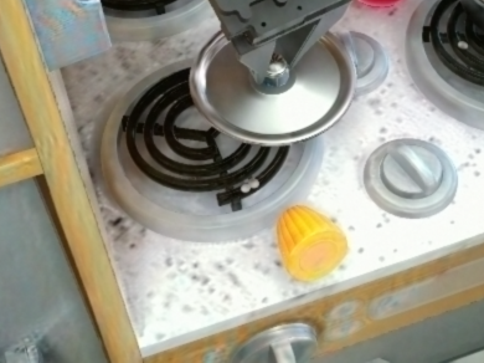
Tell me how wide the stove knob at x=420, y=175 is. Reply in plain English.
=> Just about 1.4 inches.
